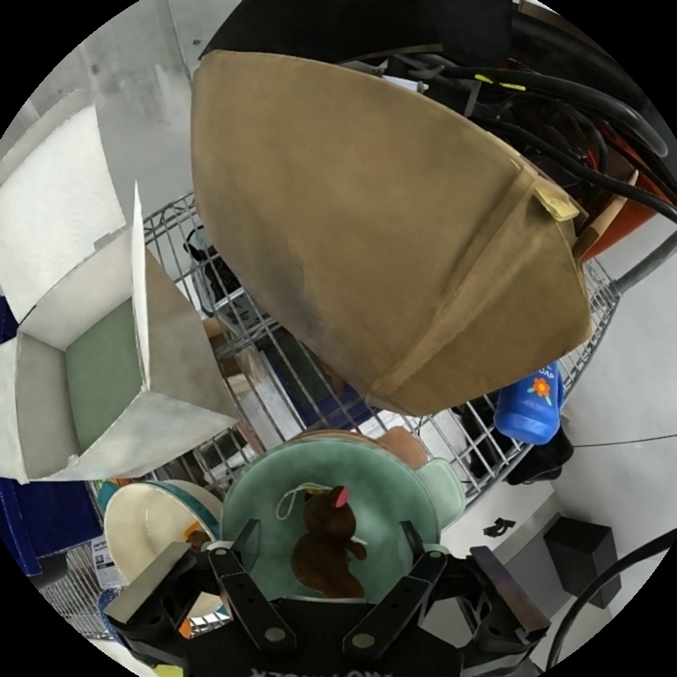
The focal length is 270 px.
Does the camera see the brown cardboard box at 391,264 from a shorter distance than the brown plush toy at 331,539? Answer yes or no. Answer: Yes.
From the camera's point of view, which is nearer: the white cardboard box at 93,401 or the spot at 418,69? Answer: The spot at 418,69.
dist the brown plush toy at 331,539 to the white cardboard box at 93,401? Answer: 20.3 cm.
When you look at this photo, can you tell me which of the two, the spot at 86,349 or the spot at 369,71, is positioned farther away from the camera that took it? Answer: The spot at 86,349.
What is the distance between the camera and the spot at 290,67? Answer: 7.7 cm.
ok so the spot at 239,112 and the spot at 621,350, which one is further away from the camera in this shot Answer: The spot at 621,350.
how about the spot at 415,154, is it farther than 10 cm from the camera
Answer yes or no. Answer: No.
